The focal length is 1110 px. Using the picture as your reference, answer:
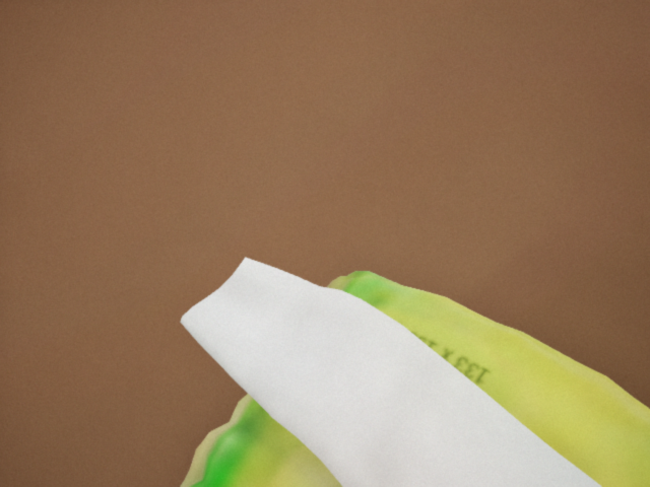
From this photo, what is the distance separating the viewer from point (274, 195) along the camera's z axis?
0.348 meters

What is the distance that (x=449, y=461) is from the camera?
0.612 ft

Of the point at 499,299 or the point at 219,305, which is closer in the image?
the point at 219,305

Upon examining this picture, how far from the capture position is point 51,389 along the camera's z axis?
0.327 meters

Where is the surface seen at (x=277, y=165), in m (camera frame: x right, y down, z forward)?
(-0.015, -0.025, 0.353)

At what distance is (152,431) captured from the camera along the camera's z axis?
316 mm

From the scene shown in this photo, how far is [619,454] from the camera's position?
235 millimetres

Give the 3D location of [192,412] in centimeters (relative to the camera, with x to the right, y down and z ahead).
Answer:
(-3.8, 4.8, 31.7)

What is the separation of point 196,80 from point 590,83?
0.129 m

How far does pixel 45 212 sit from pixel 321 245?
92 mm

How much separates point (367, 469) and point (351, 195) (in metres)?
0.160

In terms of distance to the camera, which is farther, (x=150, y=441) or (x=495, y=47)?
(x=495, y=47)

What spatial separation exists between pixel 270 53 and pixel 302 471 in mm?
176

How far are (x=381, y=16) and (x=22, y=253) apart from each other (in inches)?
5.58

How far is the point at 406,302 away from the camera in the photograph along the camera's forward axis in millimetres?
263

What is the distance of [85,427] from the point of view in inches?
12.59

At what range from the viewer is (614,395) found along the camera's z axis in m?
0.244

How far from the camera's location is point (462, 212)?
1.098 feet

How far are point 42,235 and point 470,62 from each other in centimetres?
14.9

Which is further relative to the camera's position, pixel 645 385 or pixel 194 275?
pixel 194 275

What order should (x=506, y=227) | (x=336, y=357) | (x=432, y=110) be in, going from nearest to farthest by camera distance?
1. (x=336, y=357)
2. (x=506, y=227)
3. (x=432, y=110)

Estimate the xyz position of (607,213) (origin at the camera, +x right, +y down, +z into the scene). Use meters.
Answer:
(0.083, -0.009, 0.327)

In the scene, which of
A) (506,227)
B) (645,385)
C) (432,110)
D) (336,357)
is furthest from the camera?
(432,110)
